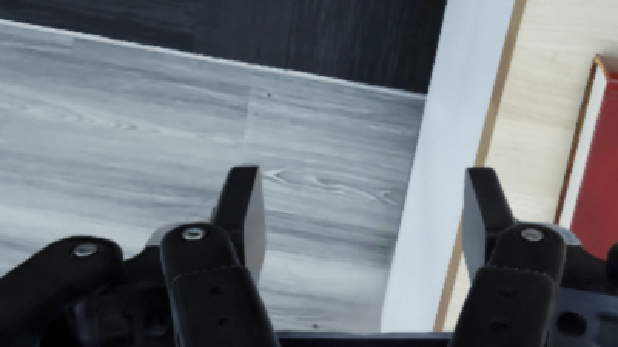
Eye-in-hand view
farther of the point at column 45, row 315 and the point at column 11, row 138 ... The point at column 11, row 138
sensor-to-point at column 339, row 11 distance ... 4.3 feet
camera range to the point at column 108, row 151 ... 4.8 feet
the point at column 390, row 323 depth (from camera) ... 3.9 feet
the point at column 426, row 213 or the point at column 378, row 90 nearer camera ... The point at column 426, row 213
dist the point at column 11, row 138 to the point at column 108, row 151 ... 0.6 feet
